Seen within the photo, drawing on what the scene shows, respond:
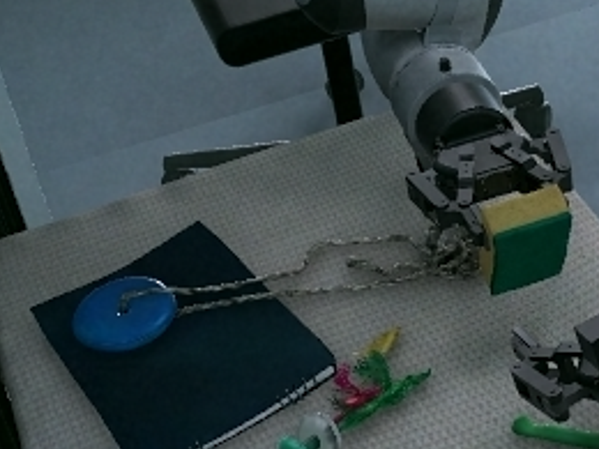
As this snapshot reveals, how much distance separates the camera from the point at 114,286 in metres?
1.567

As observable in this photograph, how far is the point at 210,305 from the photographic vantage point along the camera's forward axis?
5.035ft

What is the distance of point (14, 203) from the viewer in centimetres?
239.2

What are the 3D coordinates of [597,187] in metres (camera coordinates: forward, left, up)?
(2.846, -0.538, 0.067)

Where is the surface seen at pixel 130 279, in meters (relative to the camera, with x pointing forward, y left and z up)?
(1.572, 0.167, -0.055)

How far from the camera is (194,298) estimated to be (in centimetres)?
155.4

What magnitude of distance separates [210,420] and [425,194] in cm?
30.1

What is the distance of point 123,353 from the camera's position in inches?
59.26

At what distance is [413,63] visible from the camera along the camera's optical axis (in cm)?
137.7

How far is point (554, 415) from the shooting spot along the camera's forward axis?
3.642 feet

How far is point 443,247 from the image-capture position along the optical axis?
5.110 ft
